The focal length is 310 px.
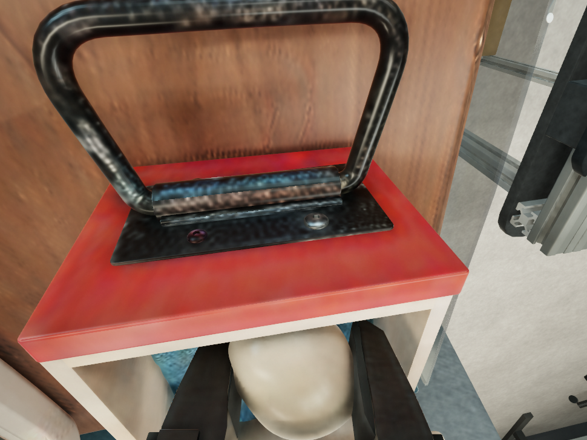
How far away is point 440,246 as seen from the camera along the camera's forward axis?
0.302ft

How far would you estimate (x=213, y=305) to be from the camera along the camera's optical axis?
0.077 meters

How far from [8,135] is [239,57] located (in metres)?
0.097

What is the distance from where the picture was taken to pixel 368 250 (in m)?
0.092

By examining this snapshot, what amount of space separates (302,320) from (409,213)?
0.051m

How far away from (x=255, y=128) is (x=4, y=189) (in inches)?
4.43

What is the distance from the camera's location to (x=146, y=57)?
0.383 feet

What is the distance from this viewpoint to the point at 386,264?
0.087m

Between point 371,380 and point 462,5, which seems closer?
point 371,380

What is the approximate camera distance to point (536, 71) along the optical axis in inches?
20.88

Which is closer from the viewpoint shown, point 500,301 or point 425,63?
point 425,63

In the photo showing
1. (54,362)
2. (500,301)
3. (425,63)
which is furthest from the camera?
(500,301)

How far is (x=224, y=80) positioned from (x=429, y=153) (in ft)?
0.352

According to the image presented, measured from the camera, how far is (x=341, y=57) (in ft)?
0.417

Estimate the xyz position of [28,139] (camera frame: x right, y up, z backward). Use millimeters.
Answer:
(-107, 33, -127)

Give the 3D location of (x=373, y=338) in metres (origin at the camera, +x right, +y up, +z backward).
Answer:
(0.027, -0.040, -0.104)

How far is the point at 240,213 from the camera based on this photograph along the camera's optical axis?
0.103 meters
